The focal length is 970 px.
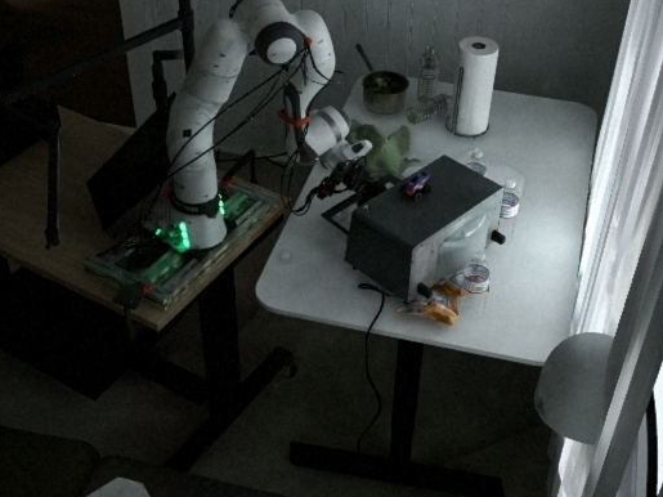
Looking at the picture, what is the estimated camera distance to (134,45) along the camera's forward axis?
2.460 m

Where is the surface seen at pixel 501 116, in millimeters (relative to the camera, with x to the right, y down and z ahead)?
(545, -423, 3134)

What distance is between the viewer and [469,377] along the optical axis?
3275 mm

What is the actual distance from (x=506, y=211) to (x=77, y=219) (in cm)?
117.2

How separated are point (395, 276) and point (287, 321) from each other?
3.657 ft

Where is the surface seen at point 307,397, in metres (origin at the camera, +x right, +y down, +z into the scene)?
(-0.080, 0.489, 3.199)

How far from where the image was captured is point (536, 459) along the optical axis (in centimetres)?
302.3

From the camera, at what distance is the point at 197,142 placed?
227.2 centimetres

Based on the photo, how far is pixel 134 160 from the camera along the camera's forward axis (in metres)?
2.698

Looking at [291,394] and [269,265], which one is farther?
[291,394]

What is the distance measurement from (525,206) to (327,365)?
93.2 cm

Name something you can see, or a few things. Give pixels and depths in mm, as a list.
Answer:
- paper towel roll [476,80]: 2901 mm
- oven [451,219]: 2400 mm
- steel pot [384,104]: 3092 mm
- water bottle [476,295]: 2360 mm
- clear plastic container [433,103]: 3094 mm

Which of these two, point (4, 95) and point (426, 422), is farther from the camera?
point (426, 422)

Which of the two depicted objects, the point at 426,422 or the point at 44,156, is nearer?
the point at 44,156

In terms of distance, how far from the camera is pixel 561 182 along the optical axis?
9.413 ft

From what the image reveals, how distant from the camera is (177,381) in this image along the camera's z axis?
120.80 inches

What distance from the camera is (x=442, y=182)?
251.6cm

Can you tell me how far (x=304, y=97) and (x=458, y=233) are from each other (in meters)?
0.509
